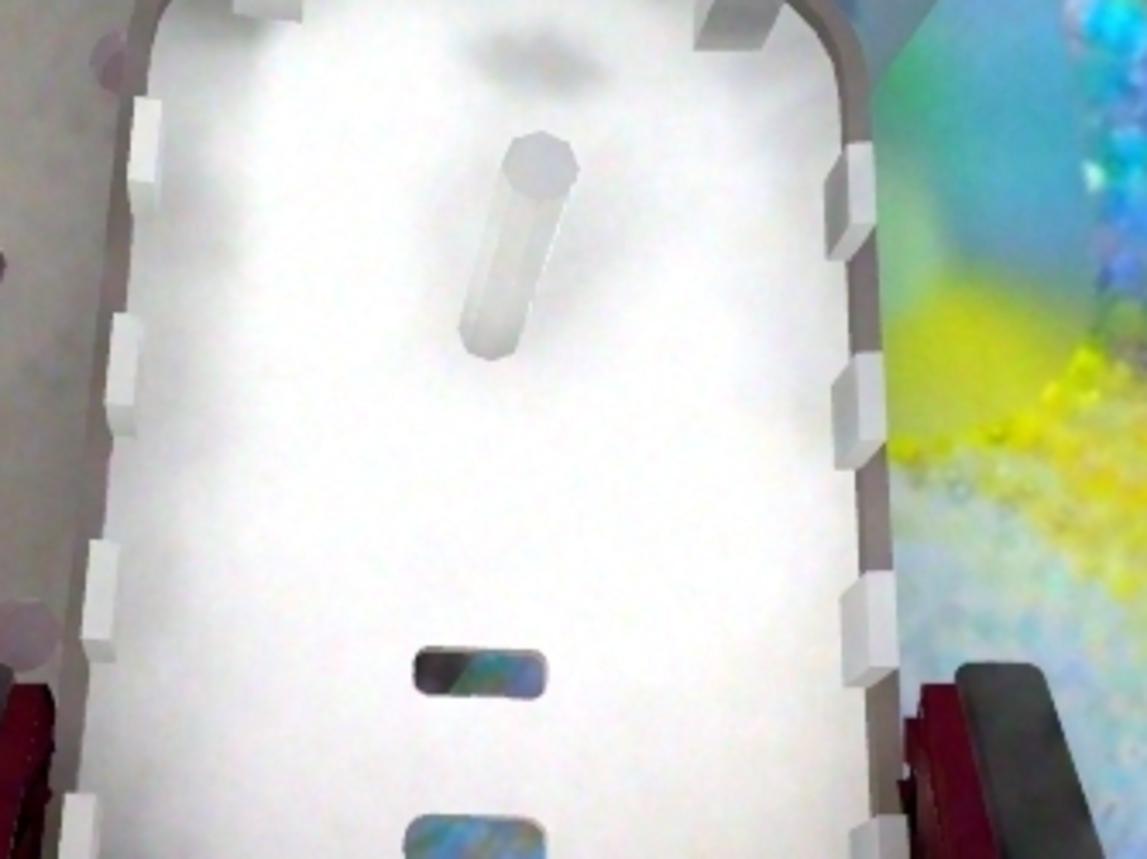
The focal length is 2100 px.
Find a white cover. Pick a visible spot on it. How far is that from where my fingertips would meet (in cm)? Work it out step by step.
Where the fingertips would meet: pixel (486, 774), depth ≈ 13.2 cm
White cover: pixel (496, 335), depth ≈ 14.1 cm
Ahead = object depth - fingertip depth = 14.1 - 13.2 = 0.9 cm
Right of the fingertips ≈ 0.0 cm
Down from the fingertips ≈ -2.7 cm
Distance = sqrt(ahead^2 + right^2 + down^2) = sqrt(0.9^2 + 0.0^2 + (-2.7)^2) = 2.8 cm
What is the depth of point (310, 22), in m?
0.153
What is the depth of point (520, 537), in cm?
14.1
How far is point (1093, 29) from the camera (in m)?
0.198
